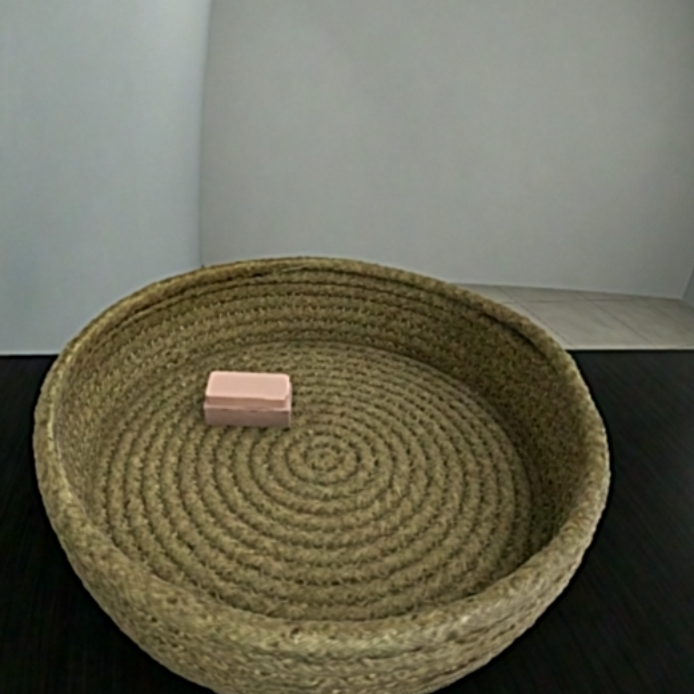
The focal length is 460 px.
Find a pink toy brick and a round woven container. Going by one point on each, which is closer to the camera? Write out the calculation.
Pink toy brick: at (235, 408), depth: about 18.7 cm
Round woven container: at (400, 517), depth: about 16.3 cm
Compare the depths: 16.3 < 18.7
Closer to the camera: round woven container
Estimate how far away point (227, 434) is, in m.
0.187
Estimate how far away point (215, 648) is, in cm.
7.6
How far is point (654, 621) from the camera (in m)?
0.131
